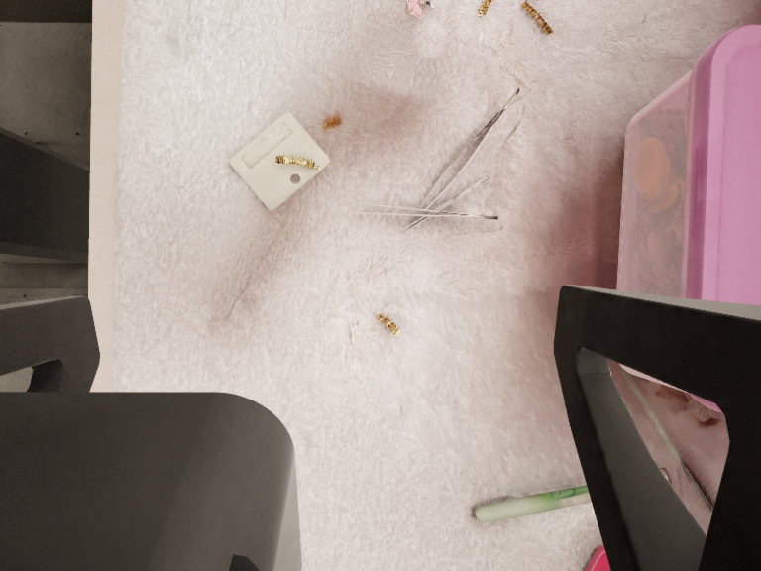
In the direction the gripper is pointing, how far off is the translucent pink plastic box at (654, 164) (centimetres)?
Approximately 24.8 cm.
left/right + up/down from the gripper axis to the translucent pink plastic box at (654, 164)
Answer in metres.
It's 0.157 m to the right and 0.034 m down in the gripper's frame.
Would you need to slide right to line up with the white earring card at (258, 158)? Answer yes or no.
No
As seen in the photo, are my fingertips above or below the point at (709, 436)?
In the photo, the fingertips are above the point at (709, 436).
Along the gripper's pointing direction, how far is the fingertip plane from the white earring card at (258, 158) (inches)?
Approximately 11.7 in.
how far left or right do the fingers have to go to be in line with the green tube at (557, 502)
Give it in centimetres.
Around 11.6 cm to the right.
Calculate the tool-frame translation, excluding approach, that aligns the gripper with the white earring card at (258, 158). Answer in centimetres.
The alignment correction needed for the white earring card at (258, 158) in the gripper frame is 6.3 cm to the left and 4.3 cm down.
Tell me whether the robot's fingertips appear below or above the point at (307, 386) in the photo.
In the photo, the robot's fingertips are above the point at (307, 386).
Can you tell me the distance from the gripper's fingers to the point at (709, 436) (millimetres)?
My estimate: 372 mm.
